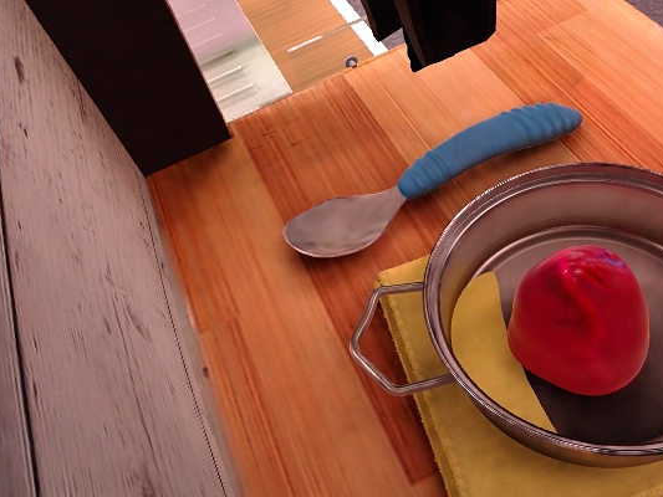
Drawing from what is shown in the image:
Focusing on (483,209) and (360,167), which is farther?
(360,167)

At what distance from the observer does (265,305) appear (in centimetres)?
25.5

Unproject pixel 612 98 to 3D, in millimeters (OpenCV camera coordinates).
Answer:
(123, -66, 278)

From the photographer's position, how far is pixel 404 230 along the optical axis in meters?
0.261

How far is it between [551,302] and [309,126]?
171 millimetres

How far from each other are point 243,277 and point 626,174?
0.150 m

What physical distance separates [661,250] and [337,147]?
14.5 centimetres

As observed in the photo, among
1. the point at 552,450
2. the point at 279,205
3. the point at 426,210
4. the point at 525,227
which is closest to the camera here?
the point at 552,450

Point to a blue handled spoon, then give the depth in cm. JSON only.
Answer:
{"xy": [358, 214], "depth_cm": 26.9}

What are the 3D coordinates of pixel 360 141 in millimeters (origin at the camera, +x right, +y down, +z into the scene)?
(13, -50, 298)

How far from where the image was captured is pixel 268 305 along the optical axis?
25.5cm

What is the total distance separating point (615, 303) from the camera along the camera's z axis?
0.172m

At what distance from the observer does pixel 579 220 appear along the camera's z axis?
23.0 cm

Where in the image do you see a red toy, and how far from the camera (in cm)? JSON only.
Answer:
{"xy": [597, 351], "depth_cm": 17.9}

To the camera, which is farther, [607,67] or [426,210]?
[607,67]

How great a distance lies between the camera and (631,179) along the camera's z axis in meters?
0.210

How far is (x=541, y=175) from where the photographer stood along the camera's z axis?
21.8 centimetres

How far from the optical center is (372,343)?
0.234 metres

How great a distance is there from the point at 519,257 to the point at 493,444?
0.231ft
